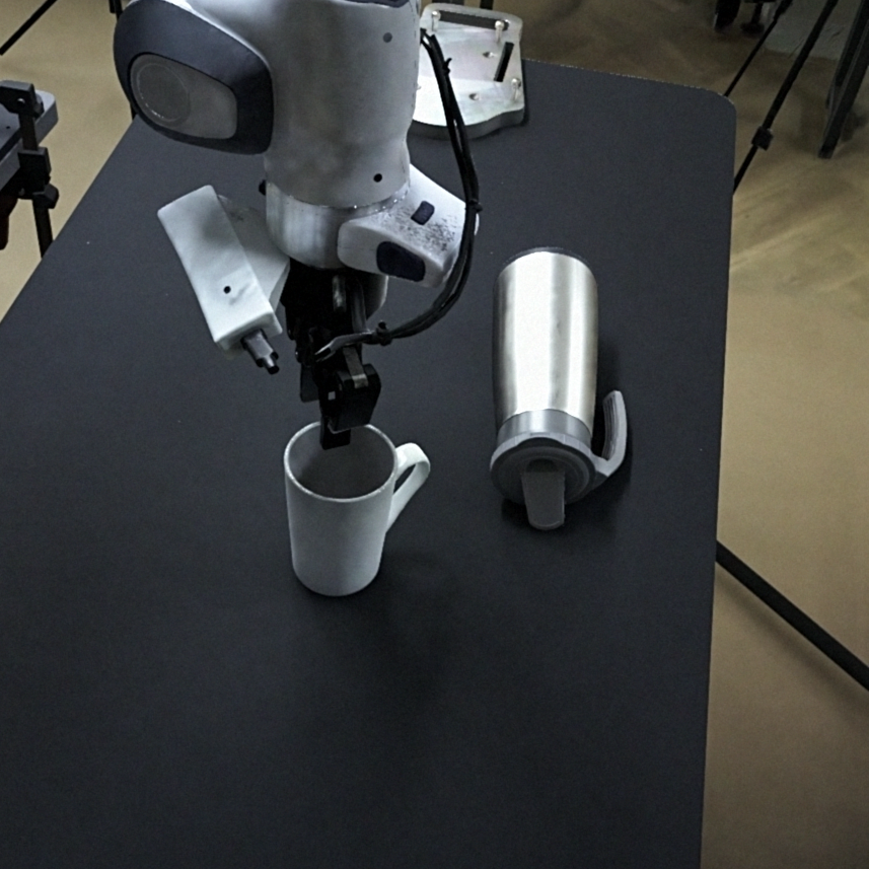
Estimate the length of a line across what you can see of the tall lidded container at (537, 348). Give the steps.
True size ≈ 9.2 cm
Opposite edges: (491, 348), (596, 348)
Apparent size = 596 - 491 = 105 px
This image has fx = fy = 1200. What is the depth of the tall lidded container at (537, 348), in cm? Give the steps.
Depth = focal length × true size / apparent size = 1200 × 9.2 / 105 = 105.1 cm
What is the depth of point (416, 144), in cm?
138.0
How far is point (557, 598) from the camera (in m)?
0.967
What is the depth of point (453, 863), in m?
0.818
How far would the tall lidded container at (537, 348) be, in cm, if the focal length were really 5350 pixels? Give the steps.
Depth = focal length × true size / apparent size = 5350 × 9.2 / 105 = 468.8 cm
